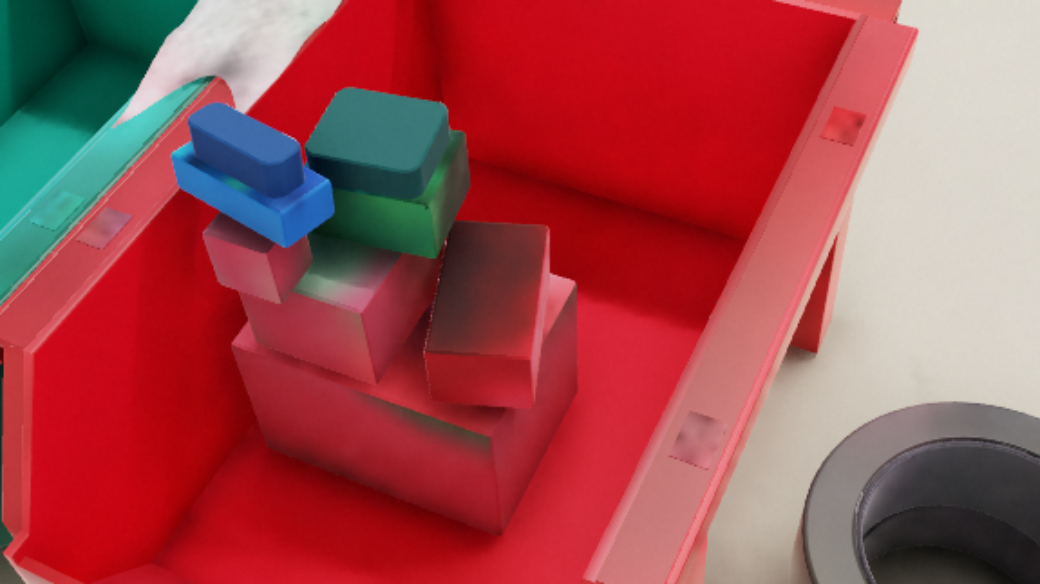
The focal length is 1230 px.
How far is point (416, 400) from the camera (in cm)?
23.4
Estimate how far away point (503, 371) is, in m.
0.22
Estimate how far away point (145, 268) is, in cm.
22.5
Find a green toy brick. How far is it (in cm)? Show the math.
Position in the image: (422, 172)
Opposite edges: (371, 245), (401, 96)
Apparent size = √((401 - 371)² + (245 - 96)²) = 152 px
Real size ≈ 2.8 cm
Distance from the camera = focal length × real size / apparent size = 1230 × 2.8 / 152 = 22.7 cm
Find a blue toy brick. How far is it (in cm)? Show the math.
Position in the image: (219, 169)
Opposite edges: (190, 136), (330, 216)
Apparent size = √((330 - 190)² + (216 - 136)²) = 161 px
Real size ≈ 2.8 cm
Distance from the camera = focal length × real size / apparent size = 1230 × 2.8 / 161 = 21.4 cm
